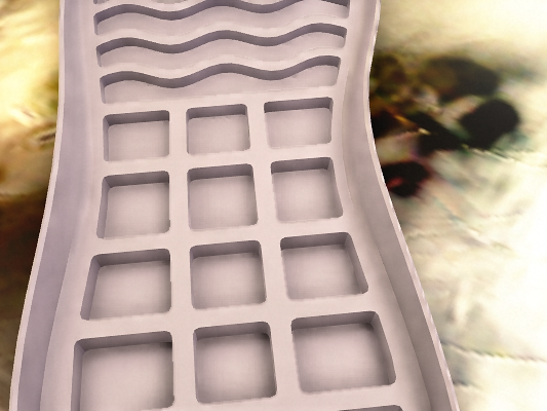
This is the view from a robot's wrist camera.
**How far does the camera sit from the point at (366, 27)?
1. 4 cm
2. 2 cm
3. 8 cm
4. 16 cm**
4.

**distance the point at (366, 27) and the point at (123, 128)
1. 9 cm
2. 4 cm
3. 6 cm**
3.

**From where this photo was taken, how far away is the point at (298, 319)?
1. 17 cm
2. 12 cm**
2.

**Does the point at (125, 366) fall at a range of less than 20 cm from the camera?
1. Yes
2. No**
1.

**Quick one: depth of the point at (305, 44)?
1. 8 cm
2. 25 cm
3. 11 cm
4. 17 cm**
4.

